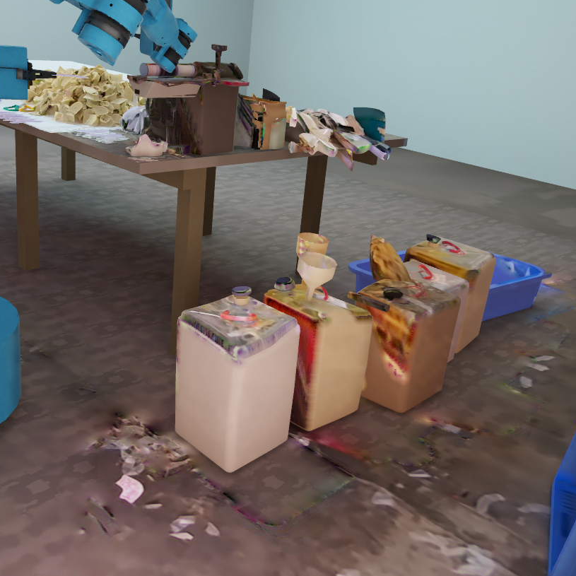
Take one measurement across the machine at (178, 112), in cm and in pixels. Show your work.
Real span ≈ 31.8 cm
Opposite edges: (143, 121), (238, 98)
Span in the image = √((238 − 143)² + (121 − 98)²) = 98 px
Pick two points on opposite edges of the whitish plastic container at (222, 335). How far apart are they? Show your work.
Real span ≈ 31.3 cm
Opposite edges: (176, 379), (293, 388)
Span in the image = √((293 − 176)² + (388 − 379)²) = 117 px
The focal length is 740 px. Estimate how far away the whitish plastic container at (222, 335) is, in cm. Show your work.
Distance = focal length × real span / span in the image = 740 × 31.3 / 117 = 198.0 cm
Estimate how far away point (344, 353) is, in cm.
208.7
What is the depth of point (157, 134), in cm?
228.4
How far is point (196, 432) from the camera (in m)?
1.941
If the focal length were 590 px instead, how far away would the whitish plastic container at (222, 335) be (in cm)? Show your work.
Distance = focal length × real span / span in the image = 590 × 31.3 / 117 = 157.8 cm
